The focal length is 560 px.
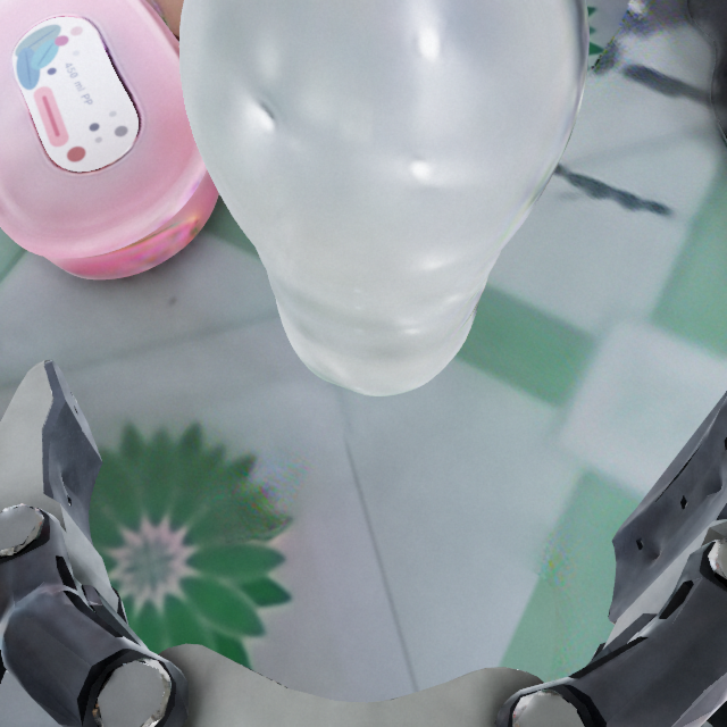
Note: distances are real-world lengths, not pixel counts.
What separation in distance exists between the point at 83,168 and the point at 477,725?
273 mm

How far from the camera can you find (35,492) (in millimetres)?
92

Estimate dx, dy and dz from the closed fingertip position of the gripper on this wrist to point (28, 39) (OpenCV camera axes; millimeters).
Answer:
(-172, -159, 150)

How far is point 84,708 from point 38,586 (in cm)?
1.9

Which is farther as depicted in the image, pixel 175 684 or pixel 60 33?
pixel 60 33

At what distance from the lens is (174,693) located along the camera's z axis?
0.06 metres

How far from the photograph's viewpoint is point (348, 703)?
0.06 meters

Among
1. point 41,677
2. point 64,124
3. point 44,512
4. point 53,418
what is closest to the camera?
point 41,677

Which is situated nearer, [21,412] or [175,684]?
[175,684]

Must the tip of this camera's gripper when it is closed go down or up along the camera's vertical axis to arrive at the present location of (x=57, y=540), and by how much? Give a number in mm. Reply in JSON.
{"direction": "down", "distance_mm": 30}

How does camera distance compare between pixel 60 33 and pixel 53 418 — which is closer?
pixel 53 418

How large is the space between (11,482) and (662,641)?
98 millimetres

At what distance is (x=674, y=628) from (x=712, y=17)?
1.235 feet

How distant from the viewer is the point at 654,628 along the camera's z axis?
66 millimetres

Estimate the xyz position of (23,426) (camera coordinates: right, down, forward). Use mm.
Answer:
(-62, 11, 101)

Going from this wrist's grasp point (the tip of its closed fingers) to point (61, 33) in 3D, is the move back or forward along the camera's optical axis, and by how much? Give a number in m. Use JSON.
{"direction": "forward", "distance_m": 0.151}

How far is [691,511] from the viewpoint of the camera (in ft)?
0.32

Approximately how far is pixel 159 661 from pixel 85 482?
0.06m

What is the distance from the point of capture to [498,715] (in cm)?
6.3

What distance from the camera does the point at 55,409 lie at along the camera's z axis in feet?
0.34

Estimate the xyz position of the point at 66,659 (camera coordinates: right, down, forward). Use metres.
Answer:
(-0.032, 0.032, 0.061)

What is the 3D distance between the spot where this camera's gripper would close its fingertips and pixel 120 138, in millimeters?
201

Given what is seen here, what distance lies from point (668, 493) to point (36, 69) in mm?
325

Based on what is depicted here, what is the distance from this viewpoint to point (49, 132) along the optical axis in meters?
0.26

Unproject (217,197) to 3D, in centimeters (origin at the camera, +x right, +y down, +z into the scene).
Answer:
(-7.6, -8.6, 29.0)

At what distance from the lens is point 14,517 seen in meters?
0.08

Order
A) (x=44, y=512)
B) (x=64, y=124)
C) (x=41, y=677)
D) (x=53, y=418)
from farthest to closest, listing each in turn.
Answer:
(x=64, y=124)
(x=53, y=418)
(x=44, y=512)
(x=41, y=677)
